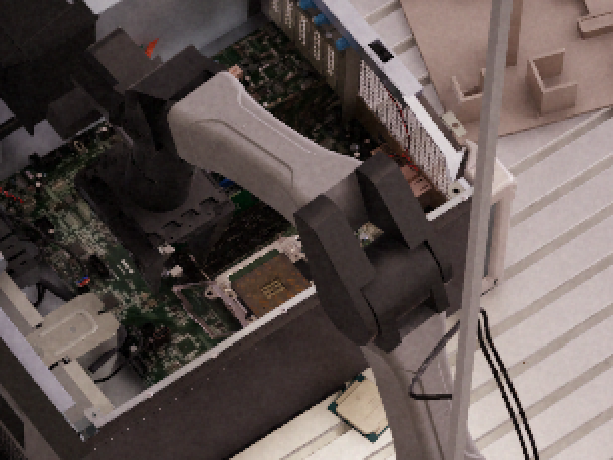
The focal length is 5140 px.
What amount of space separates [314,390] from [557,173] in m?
0.318

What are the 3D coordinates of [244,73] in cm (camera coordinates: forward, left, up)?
(453.9, 5.5, 13.8)

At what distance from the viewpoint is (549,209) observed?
4.501m

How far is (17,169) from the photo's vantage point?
14.733ft

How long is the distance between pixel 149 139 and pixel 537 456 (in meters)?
0.429

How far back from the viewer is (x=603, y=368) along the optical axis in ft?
14.534

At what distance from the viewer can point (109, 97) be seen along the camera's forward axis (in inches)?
165.65

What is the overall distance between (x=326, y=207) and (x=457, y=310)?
0.490 metres

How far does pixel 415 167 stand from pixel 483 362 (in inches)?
7.02

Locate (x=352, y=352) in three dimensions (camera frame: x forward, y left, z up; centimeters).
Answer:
(436.6, -3.9, -10.4)

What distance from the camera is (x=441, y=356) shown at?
407.1 cm

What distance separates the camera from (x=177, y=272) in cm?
441.3

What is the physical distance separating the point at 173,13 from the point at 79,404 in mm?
401

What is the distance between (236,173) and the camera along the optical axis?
13.385 ft

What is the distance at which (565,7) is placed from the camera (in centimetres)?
460.4

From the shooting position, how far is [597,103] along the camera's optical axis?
4.553 meters

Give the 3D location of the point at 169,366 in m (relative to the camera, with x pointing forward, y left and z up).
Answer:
(4.384, 0.117, -0.117)
